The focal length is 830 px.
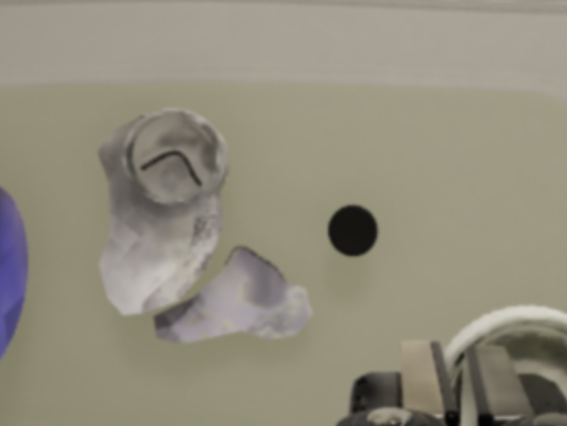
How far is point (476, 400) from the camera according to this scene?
97mm

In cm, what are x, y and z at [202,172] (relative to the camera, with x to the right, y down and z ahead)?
(-1.6, -0.8, 17.5)

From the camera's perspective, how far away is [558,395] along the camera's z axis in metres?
0.110

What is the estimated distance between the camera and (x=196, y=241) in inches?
6.91

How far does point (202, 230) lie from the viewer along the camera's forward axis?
6.91 inches

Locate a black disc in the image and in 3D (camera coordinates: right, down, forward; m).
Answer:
(353, 238), at (0.015, 0.005, 0.171)

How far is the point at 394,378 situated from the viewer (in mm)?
121

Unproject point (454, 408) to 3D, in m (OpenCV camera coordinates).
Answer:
(0.020, 0.023, 0.095)

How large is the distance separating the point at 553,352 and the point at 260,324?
7.1 centimetres

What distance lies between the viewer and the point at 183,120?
17.5 centimetres

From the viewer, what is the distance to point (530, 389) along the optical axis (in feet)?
0.371

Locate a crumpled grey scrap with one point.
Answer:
[146,273]

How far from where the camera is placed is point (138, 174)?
0.175 metres
